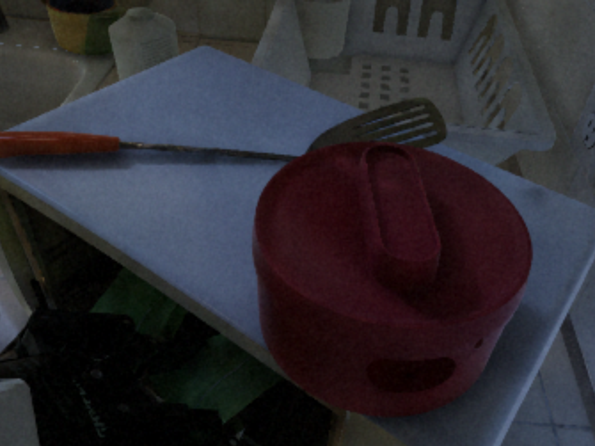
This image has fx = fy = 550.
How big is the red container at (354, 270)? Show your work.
Physical size ≈ 13.2 cm
Edges: (316, 396), (438, 152)
Size in the image = √((438 − 316)² + (396 − 152)²) = 273 px
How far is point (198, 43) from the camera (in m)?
0.93
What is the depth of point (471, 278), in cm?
21.7
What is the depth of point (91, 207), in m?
0.31
